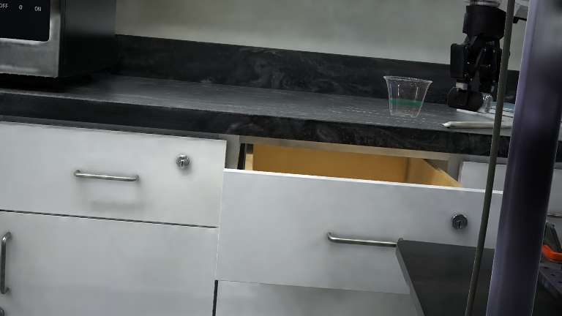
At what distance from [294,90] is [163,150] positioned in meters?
0.649

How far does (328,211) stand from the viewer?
104.0cm

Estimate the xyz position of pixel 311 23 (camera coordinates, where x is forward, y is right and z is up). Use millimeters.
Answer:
(1876, 76, 338)

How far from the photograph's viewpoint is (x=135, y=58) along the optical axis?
6.100ft

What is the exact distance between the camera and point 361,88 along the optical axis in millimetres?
1889

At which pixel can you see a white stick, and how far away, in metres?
(485, 124), 1.381 metres

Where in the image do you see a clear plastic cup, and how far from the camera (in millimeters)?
(401, 103), 1456 millimeters

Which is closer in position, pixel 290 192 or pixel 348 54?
pixel 290 192

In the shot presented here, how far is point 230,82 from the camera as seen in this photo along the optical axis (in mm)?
1876

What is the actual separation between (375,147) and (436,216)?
0.310 m

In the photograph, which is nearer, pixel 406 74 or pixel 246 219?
pixel 246 219

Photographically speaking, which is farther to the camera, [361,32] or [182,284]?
[361,32]

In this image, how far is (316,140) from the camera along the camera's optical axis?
129.9 centimetres

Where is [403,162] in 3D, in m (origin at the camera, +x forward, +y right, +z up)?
(1.550, 0.253, -0.008)

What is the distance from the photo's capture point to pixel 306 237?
1.045 m

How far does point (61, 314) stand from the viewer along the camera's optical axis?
1.346 m

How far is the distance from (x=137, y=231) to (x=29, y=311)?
0.245 m

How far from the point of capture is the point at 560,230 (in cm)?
135.1

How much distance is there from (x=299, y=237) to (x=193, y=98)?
1.698 feet
